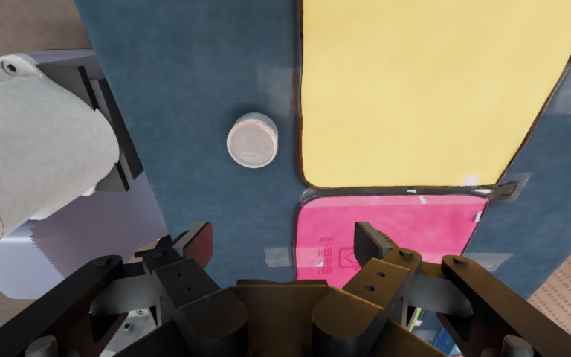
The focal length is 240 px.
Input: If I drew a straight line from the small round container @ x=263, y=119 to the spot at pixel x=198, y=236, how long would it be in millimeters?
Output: 189mm
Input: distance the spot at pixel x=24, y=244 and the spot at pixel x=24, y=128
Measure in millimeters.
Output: 280mm
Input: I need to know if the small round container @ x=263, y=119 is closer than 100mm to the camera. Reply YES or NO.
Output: NO
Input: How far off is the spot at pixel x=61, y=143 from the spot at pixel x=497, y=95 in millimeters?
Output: 487mm
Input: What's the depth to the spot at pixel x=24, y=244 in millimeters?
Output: 385mm
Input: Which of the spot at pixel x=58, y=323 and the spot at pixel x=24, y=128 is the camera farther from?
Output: the spot at pixel x=24, y=128
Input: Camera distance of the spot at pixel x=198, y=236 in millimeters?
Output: 119mm
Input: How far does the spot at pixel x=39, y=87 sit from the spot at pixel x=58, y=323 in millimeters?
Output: 310mm
